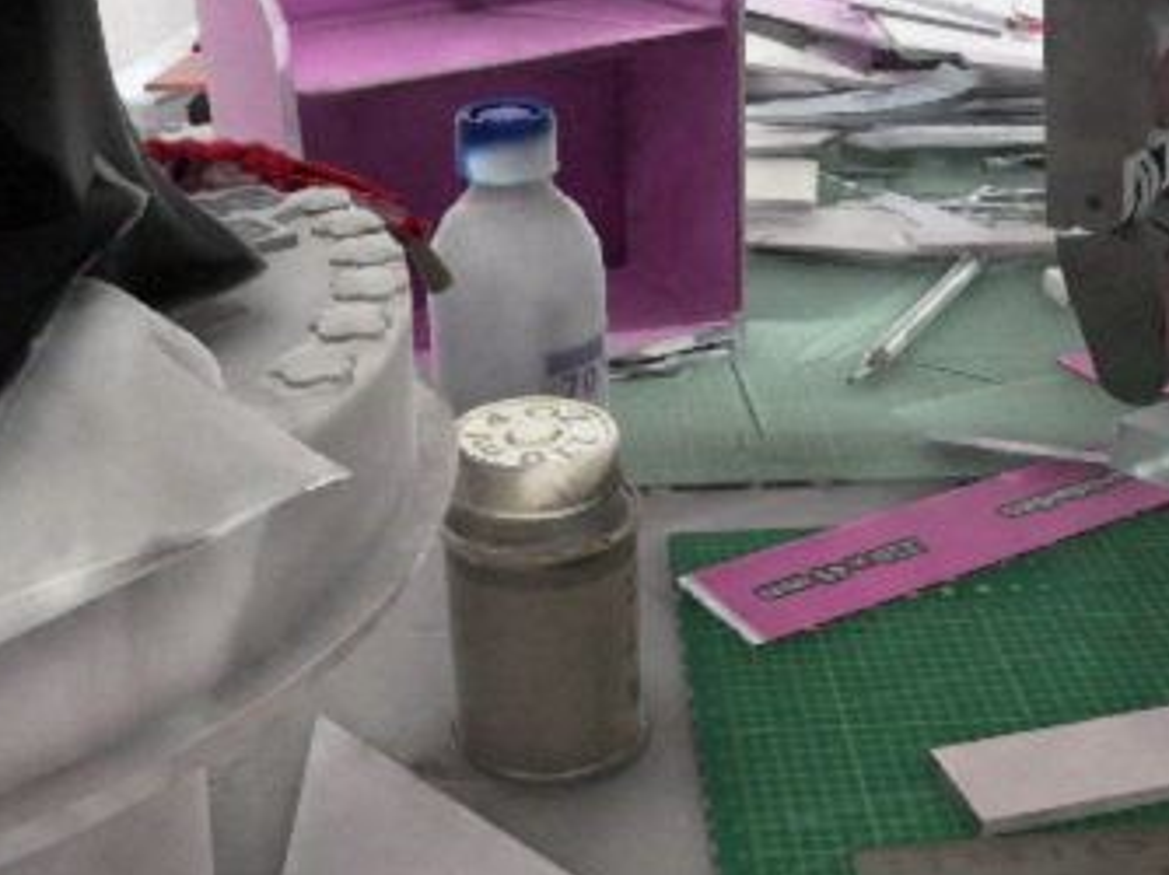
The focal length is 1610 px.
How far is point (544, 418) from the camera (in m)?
0.422
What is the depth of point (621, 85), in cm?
71.3
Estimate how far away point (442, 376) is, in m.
0.497
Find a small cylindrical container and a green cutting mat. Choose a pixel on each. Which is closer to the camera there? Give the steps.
Small cylindrical container: at (572, 705), depth ≈ 41.9 cm
Green cutting mat: at (918, 684), depth ≈ 46.1 cm
Compare the depths: 41.9 < 46.1
Closer: small cylindrical container
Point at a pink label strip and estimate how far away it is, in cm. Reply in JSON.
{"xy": [1097, 498], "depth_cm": 55.3}
